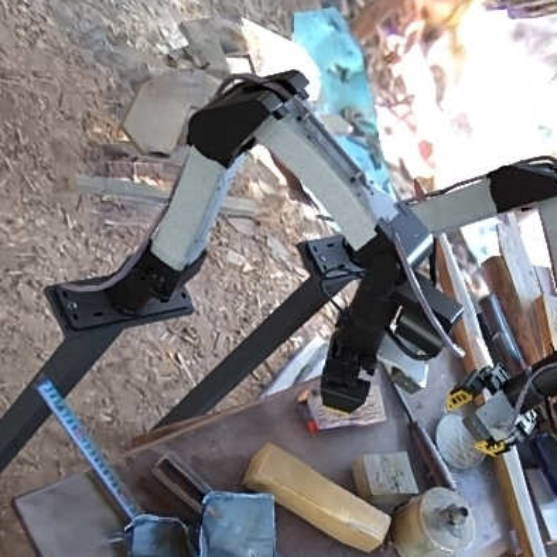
d(the long thin wooden strip @ [533, 542], the dark pipe @ [489, 311]) (cm)	42
the spot at [79, 328] observed depth (cm)	165
the long thin wooden strip @ [533, 542] z-depth (cm)	186
the spot at [390, 529] distance from viewpoint (cm)	176
the spot at [163, 187] behind the spot at [518, 513] (depth) (cm)	103
lens-to-dark pipe @ [489, 311] distance (cm)	209
the spot at [307, 252] depth (cm)	196
which farther the spot at [239, 110] or the spot at [291, 300]	spot at [291, 300]
